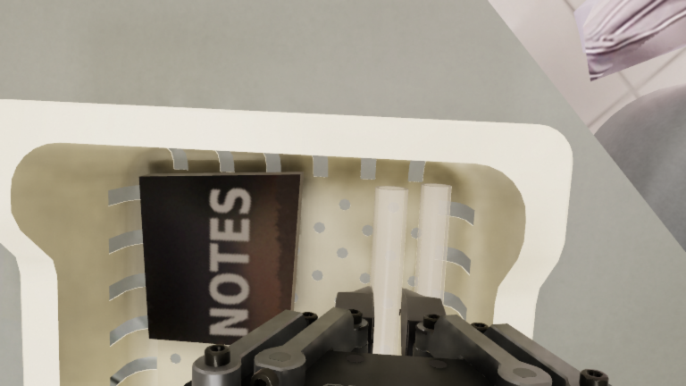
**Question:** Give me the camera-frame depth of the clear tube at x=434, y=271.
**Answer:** about 24.1 cm

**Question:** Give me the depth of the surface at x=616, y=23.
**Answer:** about 71.4 cm

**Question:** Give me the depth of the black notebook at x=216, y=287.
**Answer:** about 24.7 cm

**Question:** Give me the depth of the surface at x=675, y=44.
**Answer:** about 72.8 cm

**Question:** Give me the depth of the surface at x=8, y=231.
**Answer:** about 18.5 cm

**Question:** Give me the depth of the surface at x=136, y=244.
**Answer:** about 25.8 cm

